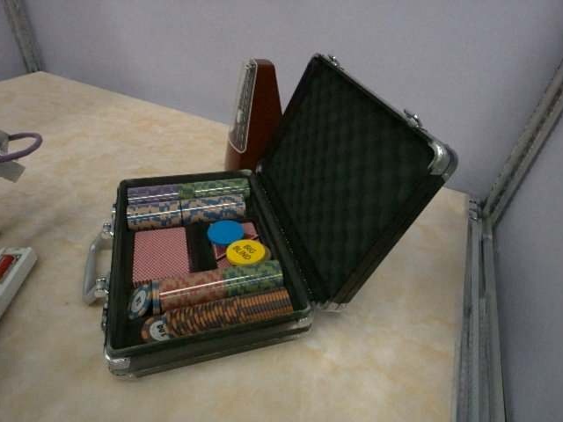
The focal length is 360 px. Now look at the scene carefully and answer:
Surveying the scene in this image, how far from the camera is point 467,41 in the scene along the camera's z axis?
57.6 cm

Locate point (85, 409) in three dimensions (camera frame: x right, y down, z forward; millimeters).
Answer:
(-176, 179, 327)

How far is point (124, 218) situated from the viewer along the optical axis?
1.624ft

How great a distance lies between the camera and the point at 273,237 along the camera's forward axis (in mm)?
488

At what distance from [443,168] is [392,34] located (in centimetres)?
42.6

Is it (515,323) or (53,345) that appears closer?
(53,345)

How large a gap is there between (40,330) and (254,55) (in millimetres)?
612

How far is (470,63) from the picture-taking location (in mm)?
591

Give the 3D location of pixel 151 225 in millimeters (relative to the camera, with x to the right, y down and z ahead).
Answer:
(-177, 20, 492)

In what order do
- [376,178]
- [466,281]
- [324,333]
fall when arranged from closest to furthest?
[376,178] → [324,333] → [466,281]

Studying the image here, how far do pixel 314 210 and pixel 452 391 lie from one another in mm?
248

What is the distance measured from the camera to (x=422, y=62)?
24.43 inches

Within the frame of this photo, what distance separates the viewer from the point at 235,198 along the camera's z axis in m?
0.53

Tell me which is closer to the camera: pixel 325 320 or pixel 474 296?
pixel 325 320

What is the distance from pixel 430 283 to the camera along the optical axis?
1.581ft

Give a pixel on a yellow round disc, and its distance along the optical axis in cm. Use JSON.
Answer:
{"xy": [255, 255], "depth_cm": 45.5}

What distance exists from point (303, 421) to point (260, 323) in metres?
0.10

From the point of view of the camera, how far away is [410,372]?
377mm
